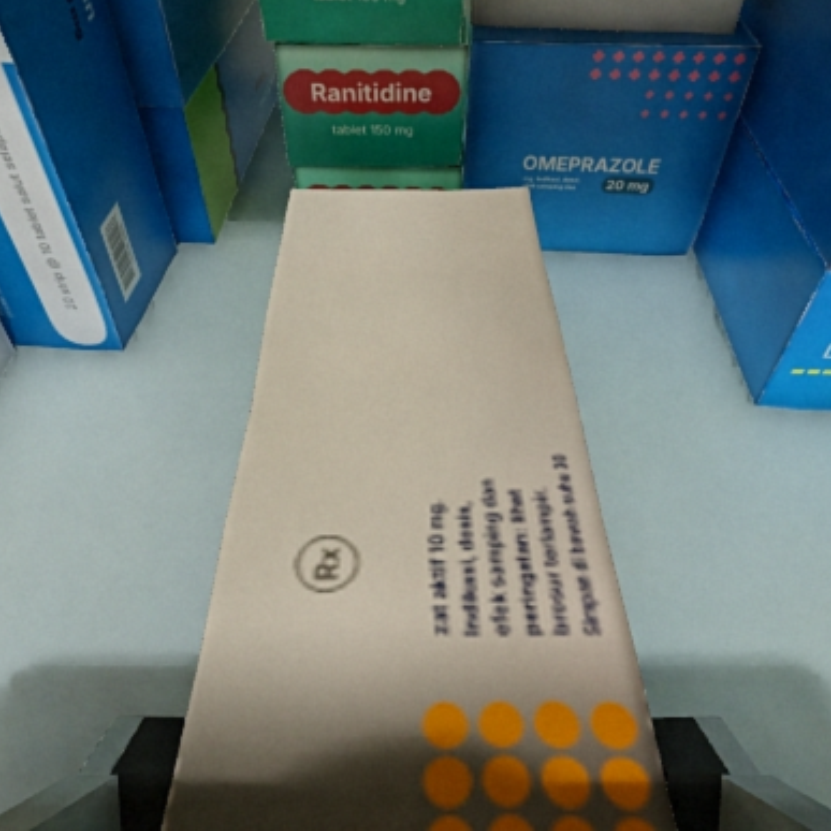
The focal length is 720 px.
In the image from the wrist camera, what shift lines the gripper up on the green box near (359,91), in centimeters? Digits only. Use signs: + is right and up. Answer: (-1.9, 14.7)
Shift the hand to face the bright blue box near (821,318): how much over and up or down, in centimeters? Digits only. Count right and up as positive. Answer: (12.1, 7.1)
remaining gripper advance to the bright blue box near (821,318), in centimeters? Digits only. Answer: 9.4
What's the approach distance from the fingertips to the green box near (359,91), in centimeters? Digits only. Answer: 13.8
